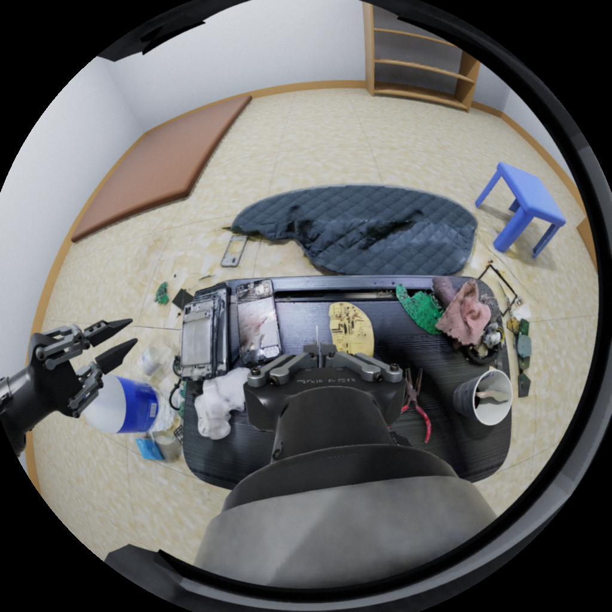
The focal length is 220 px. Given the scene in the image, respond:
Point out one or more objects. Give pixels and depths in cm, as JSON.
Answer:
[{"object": "quilted blanket", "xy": [351, 213], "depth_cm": 70.3}, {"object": "white crumpled wad", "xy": [229, 392], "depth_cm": 32.8}, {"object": "opened phone", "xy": [263, 338], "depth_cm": 37.1}, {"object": "red-handled pliers", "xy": [412, 397], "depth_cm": 30.3}]

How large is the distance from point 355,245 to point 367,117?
124.3 centimetres

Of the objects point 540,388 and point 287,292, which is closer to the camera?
point 287,292

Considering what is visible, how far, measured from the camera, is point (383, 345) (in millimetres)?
347

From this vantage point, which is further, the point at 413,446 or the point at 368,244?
the point at 368,244

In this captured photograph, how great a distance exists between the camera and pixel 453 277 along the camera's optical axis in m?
0.372

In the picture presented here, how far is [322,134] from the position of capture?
42.21 inches

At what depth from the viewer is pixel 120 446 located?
1.807 ft

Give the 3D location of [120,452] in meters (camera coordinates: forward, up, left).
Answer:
(0.540, -0.587, 0.742)

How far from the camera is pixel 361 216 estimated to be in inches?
27.62

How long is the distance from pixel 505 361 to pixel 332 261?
0.536 meters

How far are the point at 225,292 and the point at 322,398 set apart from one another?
36.8cm

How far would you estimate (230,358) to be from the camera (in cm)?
37.1

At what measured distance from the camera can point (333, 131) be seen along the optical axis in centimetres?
107.8

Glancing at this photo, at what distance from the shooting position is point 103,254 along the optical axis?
974 millimetres

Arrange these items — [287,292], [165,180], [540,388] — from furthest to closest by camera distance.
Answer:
1. [165,180]
2. [540,388]
3. [287,292]

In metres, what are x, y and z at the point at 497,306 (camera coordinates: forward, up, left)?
(0.337, -0.001, -0.385)

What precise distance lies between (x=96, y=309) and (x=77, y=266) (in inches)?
26.65
